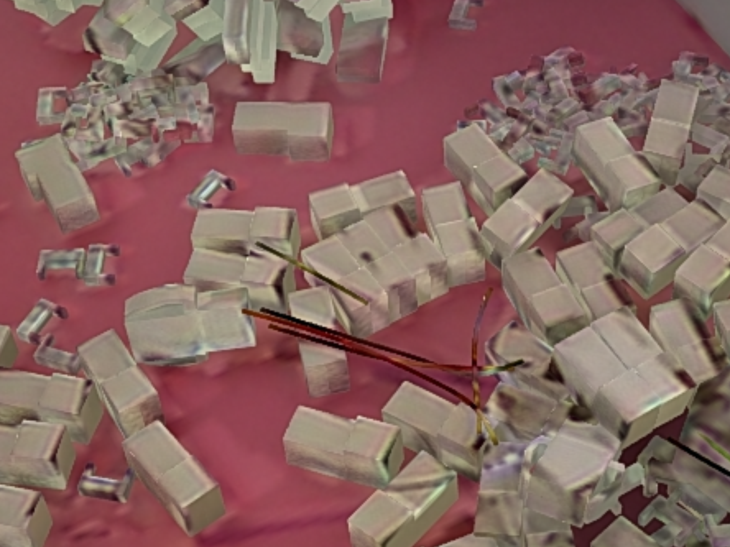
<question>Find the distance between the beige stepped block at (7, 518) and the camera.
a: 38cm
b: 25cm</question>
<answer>a</answer>
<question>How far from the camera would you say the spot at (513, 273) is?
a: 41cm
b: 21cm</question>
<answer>a</answer>
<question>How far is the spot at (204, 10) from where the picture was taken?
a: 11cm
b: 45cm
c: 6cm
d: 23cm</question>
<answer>b</answer>
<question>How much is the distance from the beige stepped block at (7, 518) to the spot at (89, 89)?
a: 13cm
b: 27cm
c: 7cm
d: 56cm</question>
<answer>a</answer>
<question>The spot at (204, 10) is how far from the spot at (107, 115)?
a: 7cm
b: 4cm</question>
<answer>b</answer>
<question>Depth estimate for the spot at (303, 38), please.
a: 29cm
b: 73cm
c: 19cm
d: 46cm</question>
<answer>d</answer>
